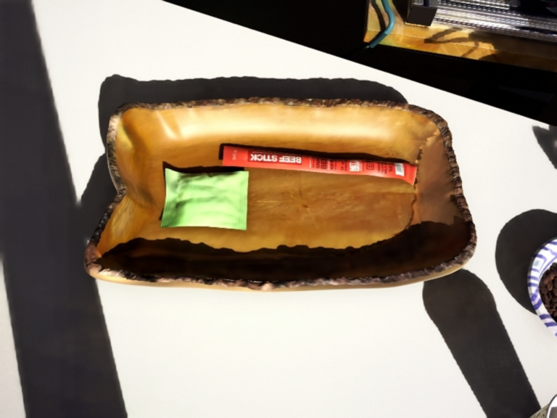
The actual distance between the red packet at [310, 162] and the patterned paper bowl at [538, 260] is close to 0.298m.
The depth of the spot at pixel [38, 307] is 0.673m.
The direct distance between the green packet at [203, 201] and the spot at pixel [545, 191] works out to 0.459m.
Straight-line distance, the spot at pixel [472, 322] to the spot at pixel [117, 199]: 0.435m.
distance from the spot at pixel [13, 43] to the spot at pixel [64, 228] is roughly 0.311m
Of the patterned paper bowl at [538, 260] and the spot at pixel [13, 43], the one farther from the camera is the spot at pixel [13, 43].
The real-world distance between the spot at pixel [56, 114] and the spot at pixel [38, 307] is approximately 0.268m.
